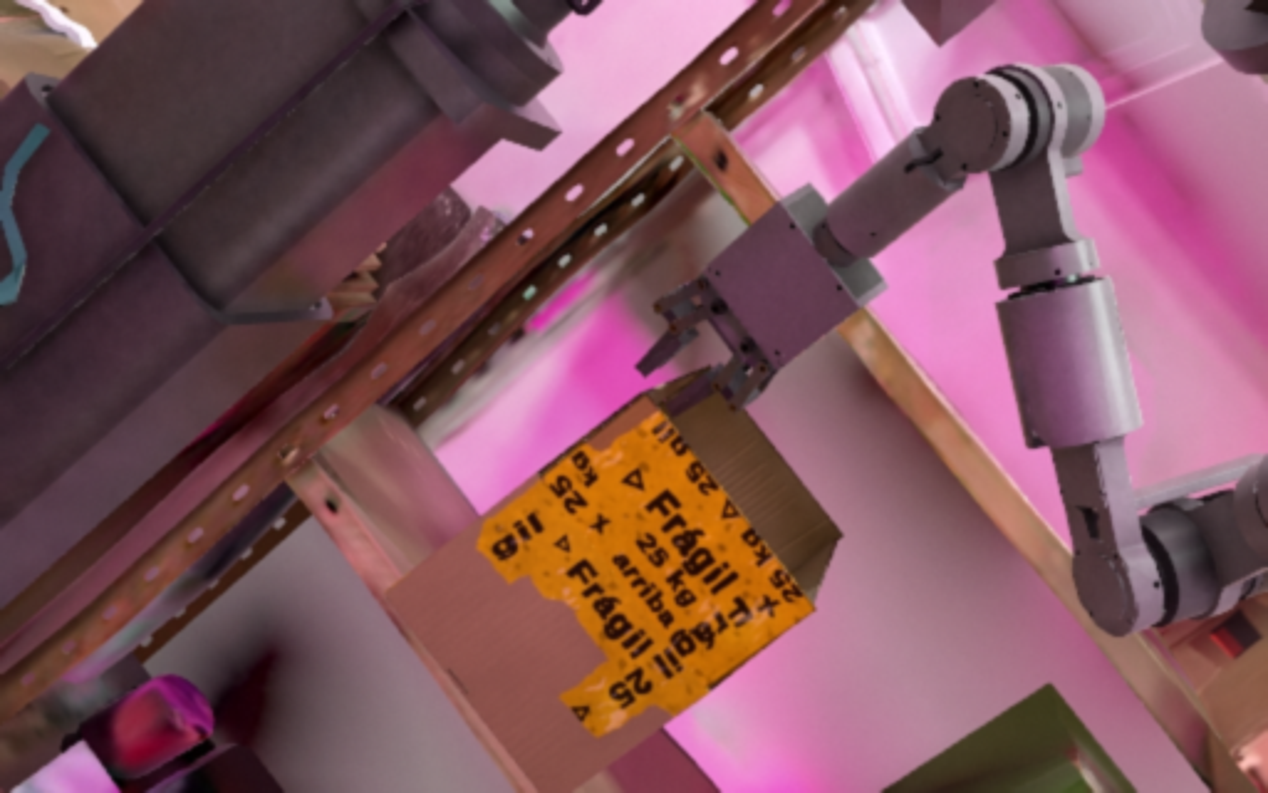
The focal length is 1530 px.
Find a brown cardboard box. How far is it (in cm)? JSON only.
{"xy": [640, 553], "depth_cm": 114.3}
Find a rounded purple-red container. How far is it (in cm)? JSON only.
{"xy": [182, 722], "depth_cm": 148.2}
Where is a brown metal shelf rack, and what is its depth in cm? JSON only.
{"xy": [407, 496], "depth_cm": 138.4}
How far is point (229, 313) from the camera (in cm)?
66.8
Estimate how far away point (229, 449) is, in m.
1.478
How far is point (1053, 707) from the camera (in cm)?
135.5
